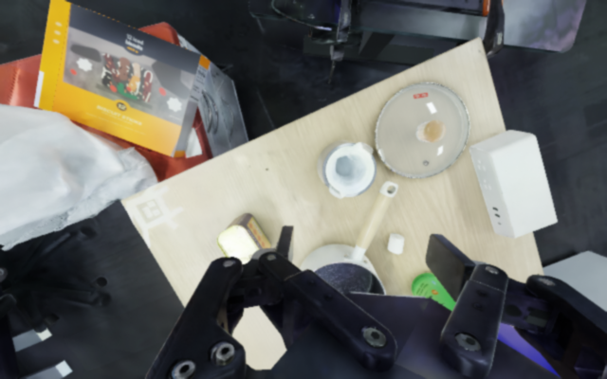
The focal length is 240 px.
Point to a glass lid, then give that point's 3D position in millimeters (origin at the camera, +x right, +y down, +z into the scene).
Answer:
(430, 115), at (219, -129, 411)

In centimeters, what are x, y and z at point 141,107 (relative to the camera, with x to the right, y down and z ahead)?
(-38.9, -19.7, 57.1)

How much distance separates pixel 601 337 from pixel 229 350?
0.114m

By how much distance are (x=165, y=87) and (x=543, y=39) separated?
779 mm

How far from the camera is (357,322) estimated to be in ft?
0.230

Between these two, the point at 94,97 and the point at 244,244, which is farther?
the point at 94,97

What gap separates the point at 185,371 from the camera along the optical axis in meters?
0.058

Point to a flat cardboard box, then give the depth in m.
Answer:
[137, 91], 0.565 m

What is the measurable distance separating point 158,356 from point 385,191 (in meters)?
0.353

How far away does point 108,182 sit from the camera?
1.878 feet

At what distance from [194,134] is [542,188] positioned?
0.734 meters

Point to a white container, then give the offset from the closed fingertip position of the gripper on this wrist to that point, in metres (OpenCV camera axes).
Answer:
[352, 162], offset (0.050, -0.080, 0.258)

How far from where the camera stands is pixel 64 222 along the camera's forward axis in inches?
22.65

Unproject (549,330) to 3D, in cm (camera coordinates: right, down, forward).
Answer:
(10.2, 5.9, 9.9)

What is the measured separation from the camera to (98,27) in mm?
542

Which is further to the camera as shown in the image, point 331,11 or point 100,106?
point 100,106

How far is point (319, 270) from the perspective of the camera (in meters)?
0.494

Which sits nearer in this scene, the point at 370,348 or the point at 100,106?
the point at 370,348

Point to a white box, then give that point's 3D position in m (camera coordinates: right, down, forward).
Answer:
[527, 201], at (0.385, 0.020, 0.409)

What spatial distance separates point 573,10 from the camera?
16.88 inches

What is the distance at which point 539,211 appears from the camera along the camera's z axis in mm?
412
